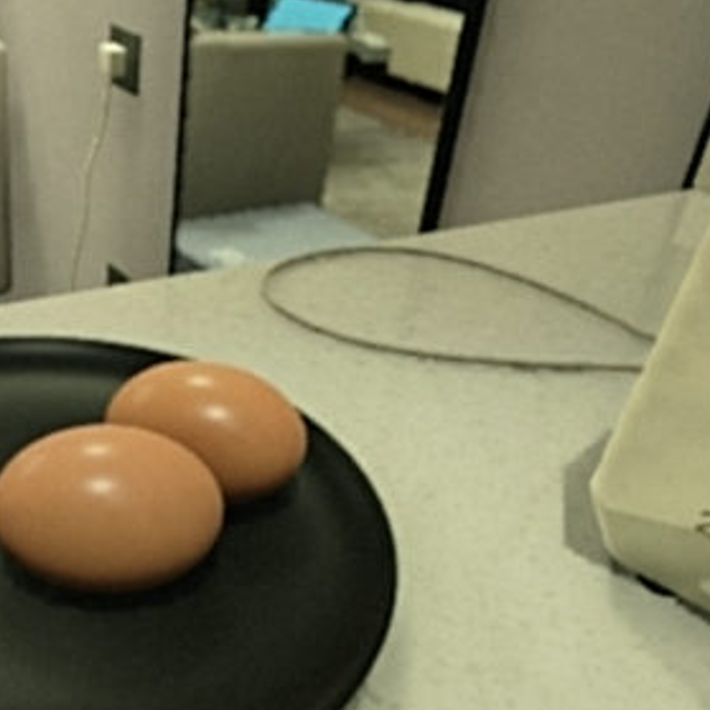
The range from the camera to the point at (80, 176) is 158.3cm.
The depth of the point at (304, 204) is 111.3cm.
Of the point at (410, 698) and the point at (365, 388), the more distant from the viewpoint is the point at (365, 388).
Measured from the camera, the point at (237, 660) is 21.9cm away.
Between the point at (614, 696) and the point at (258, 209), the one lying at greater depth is the point at (258, 209).
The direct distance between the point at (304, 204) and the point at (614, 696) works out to 91.7cm.
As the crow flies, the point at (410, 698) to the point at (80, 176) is 149.5cm.
